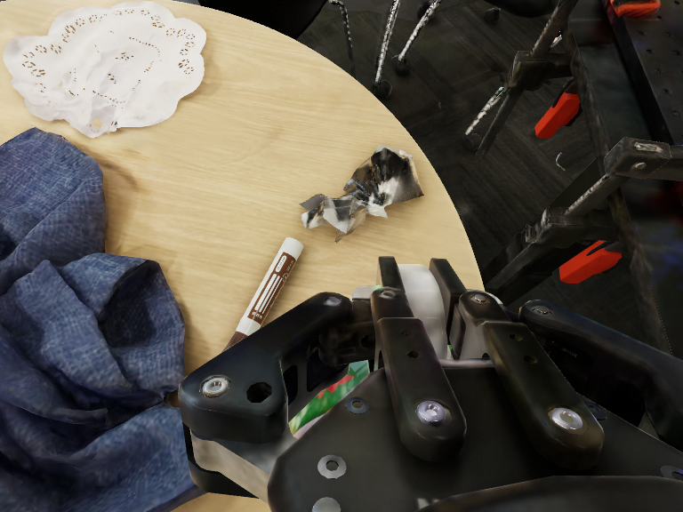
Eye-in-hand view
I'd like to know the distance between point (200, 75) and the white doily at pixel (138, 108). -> ~7.9 cm
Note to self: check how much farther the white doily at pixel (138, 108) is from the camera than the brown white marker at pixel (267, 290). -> ~10.3 cm
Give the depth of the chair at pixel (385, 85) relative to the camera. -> ~137.3 cm
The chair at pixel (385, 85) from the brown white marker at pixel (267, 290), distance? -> ~127.0 cm
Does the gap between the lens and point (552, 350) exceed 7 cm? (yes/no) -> yes
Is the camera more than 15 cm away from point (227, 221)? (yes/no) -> yes
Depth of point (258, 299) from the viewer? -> ~30.6 cm
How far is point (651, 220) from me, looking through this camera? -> ~28.1 cm
